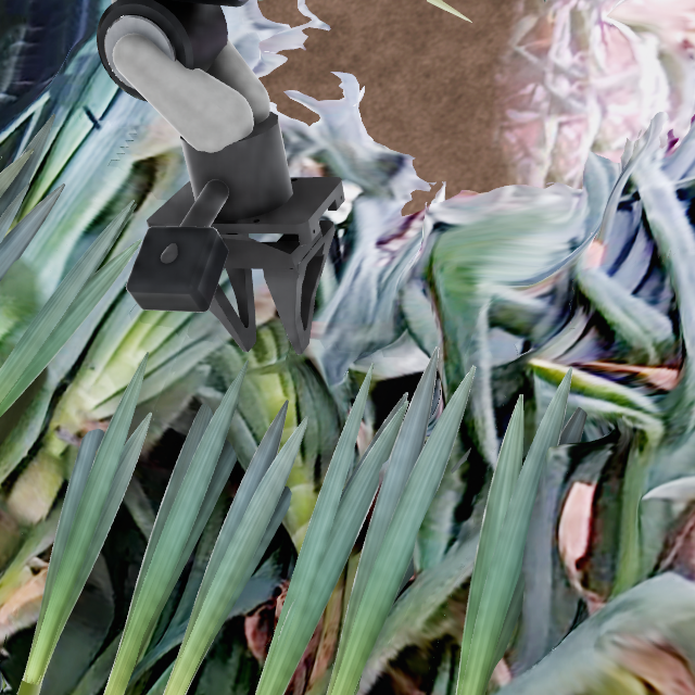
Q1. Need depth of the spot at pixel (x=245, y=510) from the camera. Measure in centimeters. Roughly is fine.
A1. Around 87cm.

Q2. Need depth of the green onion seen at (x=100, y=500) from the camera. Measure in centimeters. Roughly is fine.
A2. Around 89cm.

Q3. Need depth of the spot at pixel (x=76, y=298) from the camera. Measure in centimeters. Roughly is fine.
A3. Around 89cm.

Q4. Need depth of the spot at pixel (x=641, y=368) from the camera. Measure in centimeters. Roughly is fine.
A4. Around 77cm.

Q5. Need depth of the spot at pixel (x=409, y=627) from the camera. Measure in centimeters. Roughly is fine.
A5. Around 72cm.

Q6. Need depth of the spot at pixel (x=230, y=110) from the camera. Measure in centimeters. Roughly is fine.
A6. Around 62cm.

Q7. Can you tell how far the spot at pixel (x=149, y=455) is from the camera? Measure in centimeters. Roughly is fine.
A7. Around 92cm.

